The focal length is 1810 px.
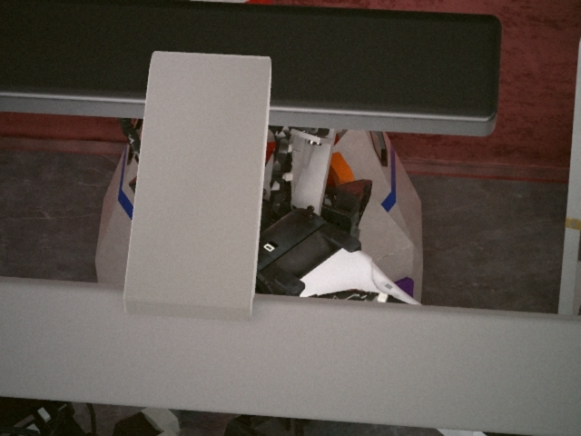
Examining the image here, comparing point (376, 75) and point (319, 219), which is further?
point (319, 219)

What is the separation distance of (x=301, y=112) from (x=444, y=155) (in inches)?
51.45

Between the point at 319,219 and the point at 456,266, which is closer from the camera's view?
the point at 319,219

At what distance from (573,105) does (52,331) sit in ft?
4.24

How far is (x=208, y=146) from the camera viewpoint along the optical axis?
0.52 meters

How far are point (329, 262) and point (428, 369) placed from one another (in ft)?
2.22

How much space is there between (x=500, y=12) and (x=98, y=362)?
1211mm

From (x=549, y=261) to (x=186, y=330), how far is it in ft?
4.05

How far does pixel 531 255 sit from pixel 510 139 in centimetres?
13.7

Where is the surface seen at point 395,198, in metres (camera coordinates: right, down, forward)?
(0.090, -0.017, 1.565)

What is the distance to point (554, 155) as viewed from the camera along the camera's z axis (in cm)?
181.0

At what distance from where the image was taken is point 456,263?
1718mm

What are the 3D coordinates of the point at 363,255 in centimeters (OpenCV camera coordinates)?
(4.8, 2.5, 119.1)

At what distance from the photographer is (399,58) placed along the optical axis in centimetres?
52.5

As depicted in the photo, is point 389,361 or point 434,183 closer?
point 389,361

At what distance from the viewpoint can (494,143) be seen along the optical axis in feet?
5.93

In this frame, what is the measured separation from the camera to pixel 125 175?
1.56 meters

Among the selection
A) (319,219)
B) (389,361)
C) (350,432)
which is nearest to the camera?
(389,361)

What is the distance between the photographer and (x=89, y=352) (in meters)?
0.52

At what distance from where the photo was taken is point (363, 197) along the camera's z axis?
141.5 centimetres

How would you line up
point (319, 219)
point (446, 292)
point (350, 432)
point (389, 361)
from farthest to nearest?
point (446, 292), point (350, 432), point (319, 219), point (389, 361)

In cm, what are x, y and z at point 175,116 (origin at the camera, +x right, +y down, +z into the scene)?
(-3.3, -2.9, 52.4)

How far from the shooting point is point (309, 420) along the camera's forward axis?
1559 mm
